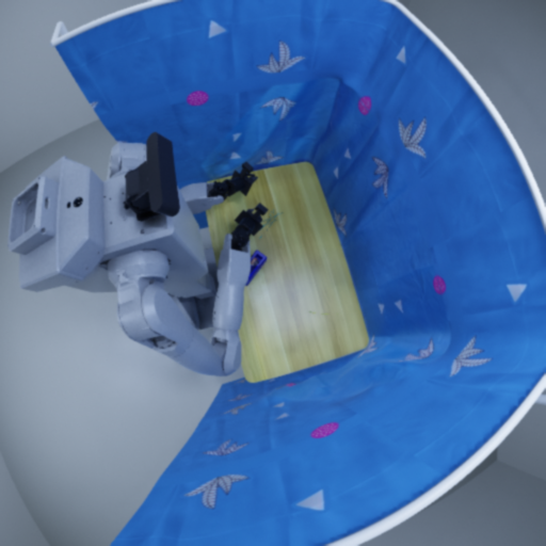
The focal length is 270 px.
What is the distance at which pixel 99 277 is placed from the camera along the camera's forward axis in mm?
614

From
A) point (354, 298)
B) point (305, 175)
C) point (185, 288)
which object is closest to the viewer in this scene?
point (185, 288)

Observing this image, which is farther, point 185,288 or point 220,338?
point 185,288

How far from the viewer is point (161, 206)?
403 millimetres

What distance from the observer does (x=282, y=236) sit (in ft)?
4.09

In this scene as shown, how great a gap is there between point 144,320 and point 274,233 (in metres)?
0.83

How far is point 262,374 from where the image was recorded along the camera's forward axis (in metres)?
1.12

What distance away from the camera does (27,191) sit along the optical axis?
0.37 meters

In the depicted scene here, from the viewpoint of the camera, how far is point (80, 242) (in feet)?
1.33

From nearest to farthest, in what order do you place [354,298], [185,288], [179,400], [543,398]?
[543,398], [185,288], [354,298], [179,400]

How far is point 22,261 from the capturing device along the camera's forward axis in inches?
15.75

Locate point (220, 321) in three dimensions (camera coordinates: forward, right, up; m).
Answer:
(0.888, -0.179, -0.164)

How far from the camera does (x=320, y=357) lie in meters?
1.15

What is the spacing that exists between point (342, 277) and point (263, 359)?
0.52m

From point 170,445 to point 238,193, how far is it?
1.86 m

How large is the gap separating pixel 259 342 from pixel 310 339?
0.748 ft

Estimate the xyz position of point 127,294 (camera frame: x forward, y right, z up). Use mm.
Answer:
(531, -320, -48)

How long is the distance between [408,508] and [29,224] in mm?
800

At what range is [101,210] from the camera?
0.49 m

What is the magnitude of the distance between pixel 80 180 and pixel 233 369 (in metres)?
0.74

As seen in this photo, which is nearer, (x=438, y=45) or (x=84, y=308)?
(x=438, y=45)

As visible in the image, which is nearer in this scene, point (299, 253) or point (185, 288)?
point (185, 288)

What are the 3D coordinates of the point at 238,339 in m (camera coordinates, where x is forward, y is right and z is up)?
(0.907, -0.120, -0.231)
